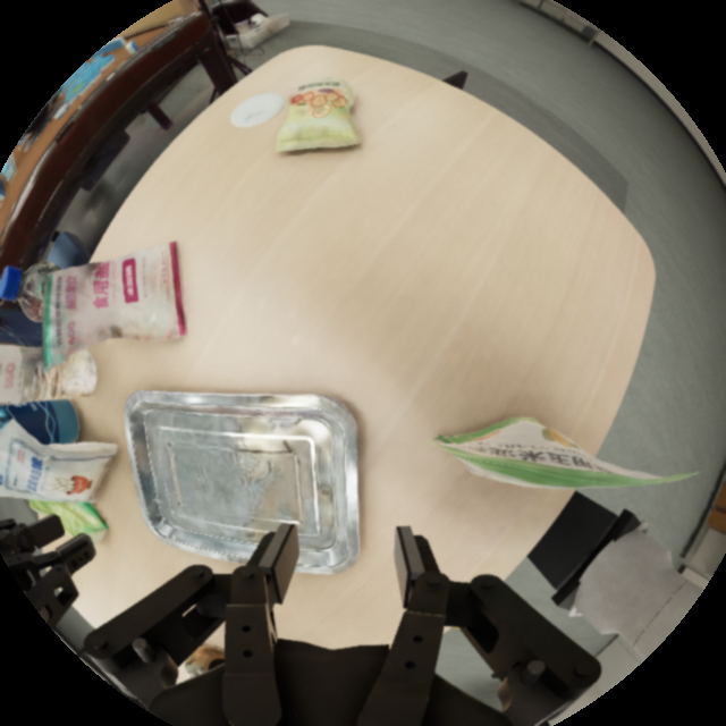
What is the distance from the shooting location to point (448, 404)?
0.802 feet

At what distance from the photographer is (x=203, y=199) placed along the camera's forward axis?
0.245m

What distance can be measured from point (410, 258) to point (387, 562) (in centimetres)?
30.5

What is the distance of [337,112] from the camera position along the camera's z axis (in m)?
0.224

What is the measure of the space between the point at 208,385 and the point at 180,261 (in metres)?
0.138

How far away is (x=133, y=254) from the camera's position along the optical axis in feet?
0.638

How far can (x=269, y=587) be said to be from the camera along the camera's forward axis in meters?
0.077

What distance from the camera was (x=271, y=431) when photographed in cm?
24.2

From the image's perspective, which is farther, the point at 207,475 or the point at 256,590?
the point at 207,475

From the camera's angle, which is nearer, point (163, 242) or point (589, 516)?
point (163, 242)

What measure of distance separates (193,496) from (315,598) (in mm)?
181

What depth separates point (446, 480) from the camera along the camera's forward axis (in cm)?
24.4

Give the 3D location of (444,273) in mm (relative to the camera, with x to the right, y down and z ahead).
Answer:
(75, -82, 245)

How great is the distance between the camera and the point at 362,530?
244mm

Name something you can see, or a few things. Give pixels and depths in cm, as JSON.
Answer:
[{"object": "white round disc", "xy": [250, 116], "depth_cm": 24.4}, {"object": "white sugar bag", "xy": [74, 469], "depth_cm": 17.9}, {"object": "green white snack bag", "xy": [565, 465], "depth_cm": 11.6}, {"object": "silver tray", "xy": [231, 487], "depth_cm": 24.3}]

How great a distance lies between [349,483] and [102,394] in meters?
0.320

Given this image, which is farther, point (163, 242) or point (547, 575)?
point (547, 575)

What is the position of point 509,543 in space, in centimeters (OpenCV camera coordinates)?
(16.6, 20.5, 24.4)
